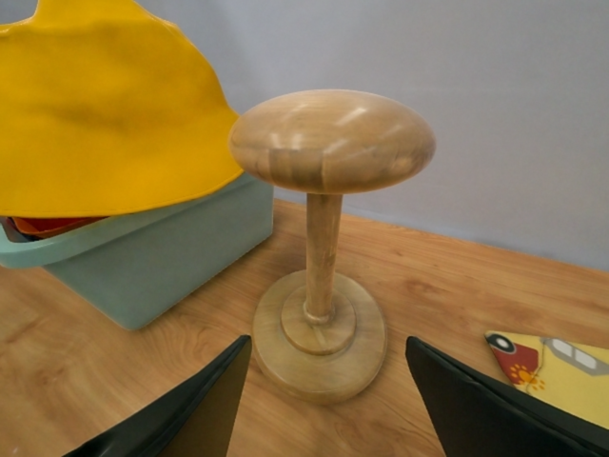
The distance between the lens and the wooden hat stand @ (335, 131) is 8.4 cm.
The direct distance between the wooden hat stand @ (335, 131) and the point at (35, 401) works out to 33.9 cm.
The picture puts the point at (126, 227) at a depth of 17.7 cm.
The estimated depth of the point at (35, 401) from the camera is 19.2 cm.
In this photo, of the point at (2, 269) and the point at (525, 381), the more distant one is the point at (2, 269).
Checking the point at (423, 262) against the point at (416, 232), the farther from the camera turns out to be the point at (416, 232).
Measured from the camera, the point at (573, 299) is 28.1 cm away.
